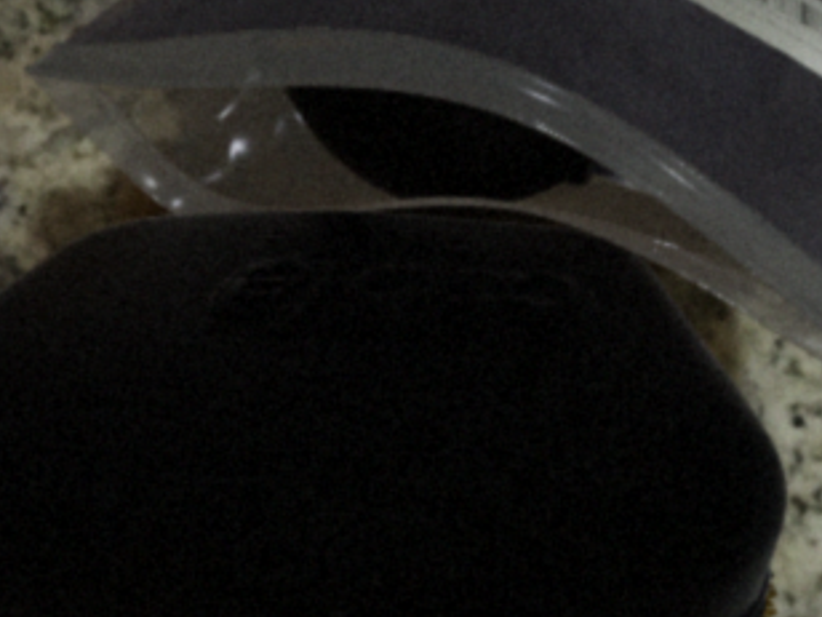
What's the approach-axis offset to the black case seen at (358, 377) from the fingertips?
1.5 cm along the approach axis.
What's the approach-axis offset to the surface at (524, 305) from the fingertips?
3.4 cm along the approach axis.
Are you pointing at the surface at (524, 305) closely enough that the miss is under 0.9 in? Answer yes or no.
no
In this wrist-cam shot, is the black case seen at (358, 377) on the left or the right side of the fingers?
Left for the black case seen at (358, 377).
